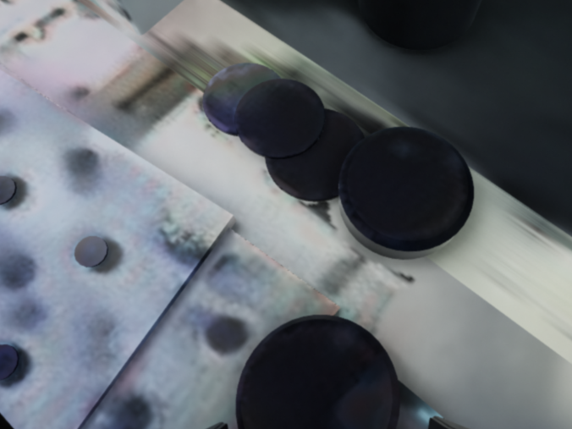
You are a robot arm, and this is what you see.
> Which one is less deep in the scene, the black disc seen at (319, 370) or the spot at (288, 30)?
black disc seen at (319, 370)
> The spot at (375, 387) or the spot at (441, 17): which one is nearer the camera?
spot at (375, 387)
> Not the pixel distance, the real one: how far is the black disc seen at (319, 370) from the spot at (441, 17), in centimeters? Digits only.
18.8
